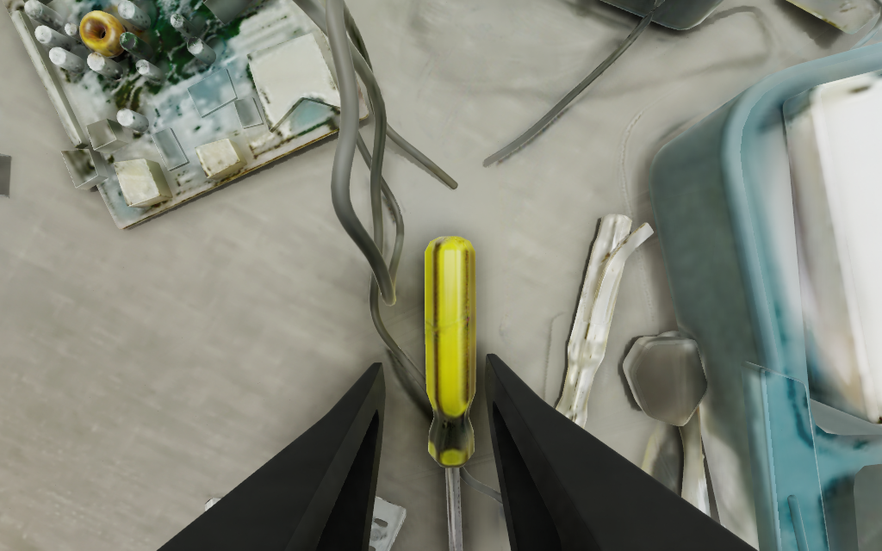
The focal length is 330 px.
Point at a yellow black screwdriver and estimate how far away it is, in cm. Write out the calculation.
Pixel: (442, 320)
Edges: (427, 393), (475, 393)
Size in pixels = 475 - 427 = 48 px
True size ≈ 1.8 cm
Distance from the camera = focal length * true size / size in pixels = 330 * 1.8 / 48 = 12.4 cm
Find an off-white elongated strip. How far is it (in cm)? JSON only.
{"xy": [615, 243], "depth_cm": 12.7}
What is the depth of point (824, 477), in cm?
10.0
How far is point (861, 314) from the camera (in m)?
0.087
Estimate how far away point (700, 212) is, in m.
0.109
